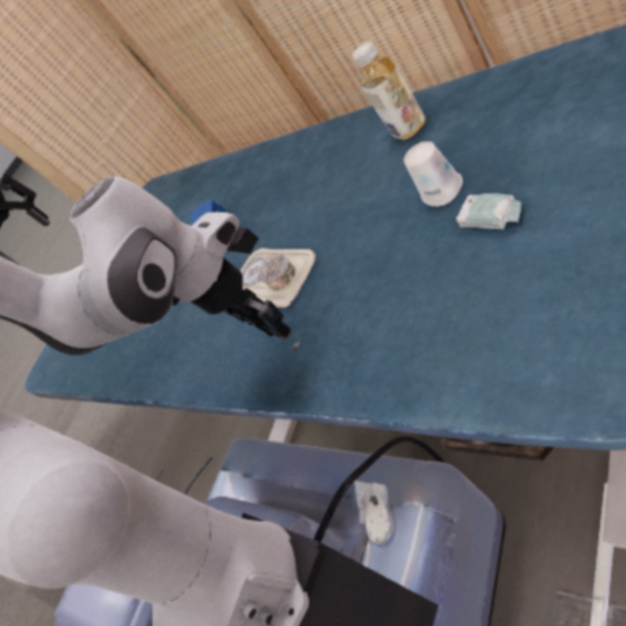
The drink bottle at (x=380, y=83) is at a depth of 985 millimeters.
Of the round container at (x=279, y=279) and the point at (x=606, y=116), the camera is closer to the point at (x=606, y=116).
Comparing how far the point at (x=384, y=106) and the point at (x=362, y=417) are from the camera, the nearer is the point at (x=362, y=417).
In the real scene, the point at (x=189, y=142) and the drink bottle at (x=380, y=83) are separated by 1068 millimeters, point to point.
